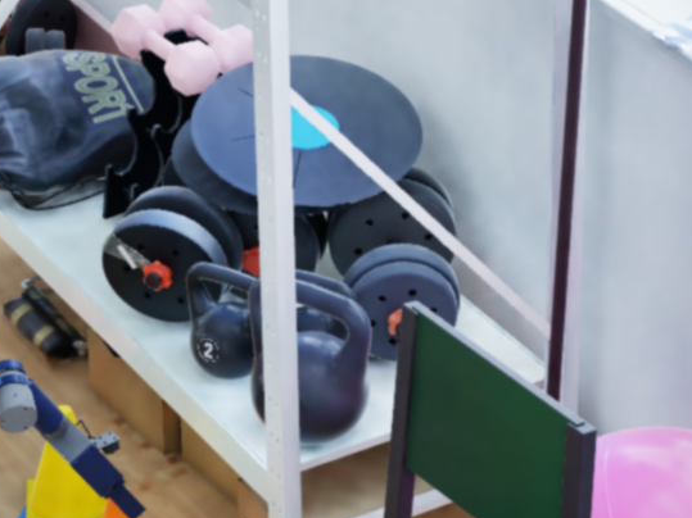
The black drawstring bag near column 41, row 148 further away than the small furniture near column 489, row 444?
yes
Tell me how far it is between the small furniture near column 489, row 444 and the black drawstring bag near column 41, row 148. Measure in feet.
4.8
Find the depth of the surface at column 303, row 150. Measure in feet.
15.4
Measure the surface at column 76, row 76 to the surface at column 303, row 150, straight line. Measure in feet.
1.8
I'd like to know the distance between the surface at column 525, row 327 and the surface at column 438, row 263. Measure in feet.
0.8
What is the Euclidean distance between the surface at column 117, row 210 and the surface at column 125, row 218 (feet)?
1.2
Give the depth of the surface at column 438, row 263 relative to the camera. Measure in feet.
15.1
